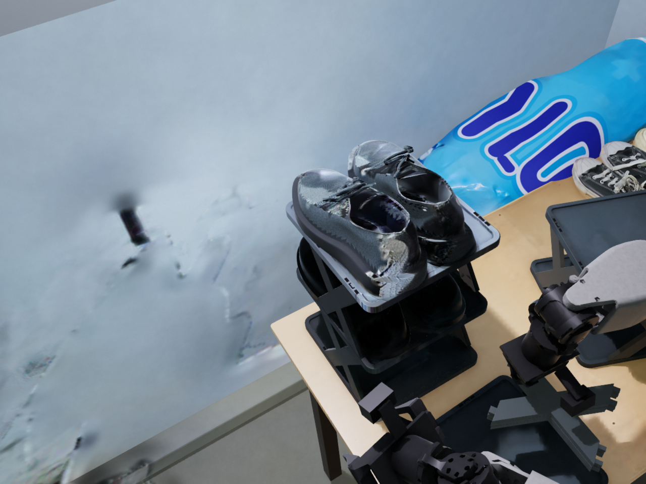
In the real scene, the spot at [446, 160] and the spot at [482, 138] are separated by 11cm, point to point.
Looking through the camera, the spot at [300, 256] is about 109cm away.
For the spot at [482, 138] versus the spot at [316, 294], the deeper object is the spot at [482, 138].
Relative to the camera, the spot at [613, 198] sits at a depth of 118cm.
